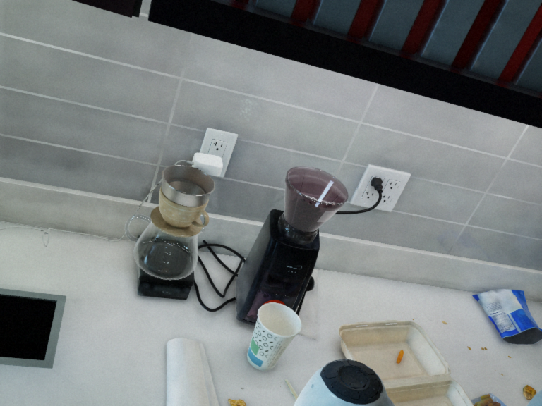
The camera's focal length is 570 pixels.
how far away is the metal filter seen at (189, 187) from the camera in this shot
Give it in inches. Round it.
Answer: 48 in
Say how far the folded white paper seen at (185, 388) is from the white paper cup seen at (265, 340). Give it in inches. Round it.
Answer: 7 in
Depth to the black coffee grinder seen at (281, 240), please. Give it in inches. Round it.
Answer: 45 in
